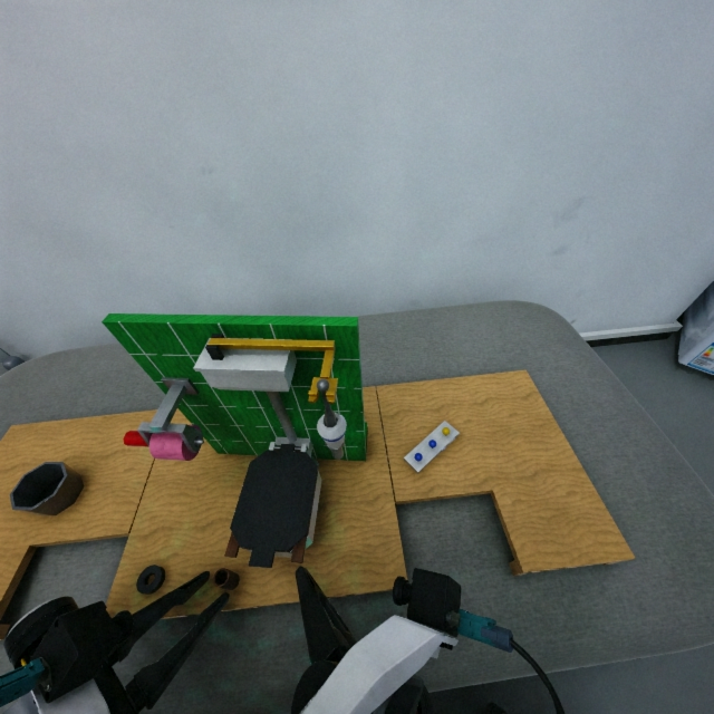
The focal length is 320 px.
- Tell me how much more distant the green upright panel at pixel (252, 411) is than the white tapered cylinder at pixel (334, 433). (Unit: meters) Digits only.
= 0.097
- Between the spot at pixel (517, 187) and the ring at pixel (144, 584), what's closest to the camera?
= ring at pixel (144, 584)
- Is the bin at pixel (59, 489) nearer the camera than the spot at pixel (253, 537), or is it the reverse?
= spot at pixel (253, 537)
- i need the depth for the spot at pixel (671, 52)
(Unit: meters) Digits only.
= 0.480
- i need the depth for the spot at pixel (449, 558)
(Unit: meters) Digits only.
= 0.351
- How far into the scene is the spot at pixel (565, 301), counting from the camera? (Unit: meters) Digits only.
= 0.847
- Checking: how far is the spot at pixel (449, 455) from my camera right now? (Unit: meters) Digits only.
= 0.396
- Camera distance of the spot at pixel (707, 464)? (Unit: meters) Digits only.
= 0.736
